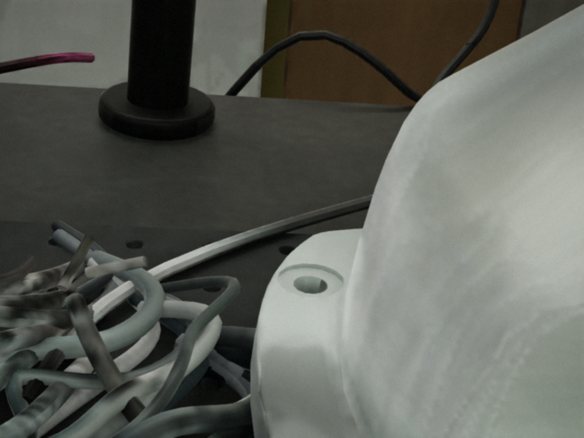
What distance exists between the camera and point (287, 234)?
39.1cm

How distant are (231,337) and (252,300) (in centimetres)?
4.6

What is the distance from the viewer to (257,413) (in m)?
0.245

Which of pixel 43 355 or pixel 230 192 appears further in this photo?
pixel 230 192

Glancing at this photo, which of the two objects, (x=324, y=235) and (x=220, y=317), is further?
(x=220, y=317)

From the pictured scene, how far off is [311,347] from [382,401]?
0.038 metres

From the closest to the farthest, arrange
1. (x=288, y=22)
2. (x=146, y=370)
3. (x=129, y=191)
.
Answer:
(x=146, y=370)
(x=129, y=191)
(x=288, y=22)

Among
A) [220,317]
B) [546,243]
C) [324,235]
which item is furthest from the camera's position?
[220,317]

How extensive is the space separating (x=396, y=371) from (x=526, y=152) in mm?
49

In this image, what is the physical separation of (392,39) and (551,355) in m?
1.565

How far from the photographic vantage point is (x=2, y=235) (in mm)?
373

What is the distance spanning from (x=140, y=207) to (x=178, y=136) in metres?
0.065

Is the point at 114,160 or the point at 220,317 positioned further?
the point at 114,160

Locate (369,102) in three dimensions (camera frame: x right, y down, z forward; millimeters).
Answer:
(119, -180, 1767)

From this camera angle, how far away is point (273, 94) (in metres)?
1.811

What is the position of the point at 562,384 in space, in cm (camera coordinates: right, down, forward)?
(4.6, 2.8, 19.5)

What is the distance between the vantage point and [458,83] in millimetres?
250

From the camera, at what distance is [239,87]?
55.6 centimetres

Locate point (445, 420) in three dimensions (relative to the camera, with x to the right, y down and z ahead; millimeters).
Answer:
(28, 36, 206)

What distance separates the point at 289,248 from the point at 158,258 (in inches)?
1.76

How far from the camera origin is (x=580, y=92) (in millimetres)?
214

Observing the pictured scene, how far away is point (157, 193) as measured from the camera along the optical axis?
0.446 metres

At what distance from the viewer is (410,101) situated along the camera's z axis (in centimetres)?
178.3
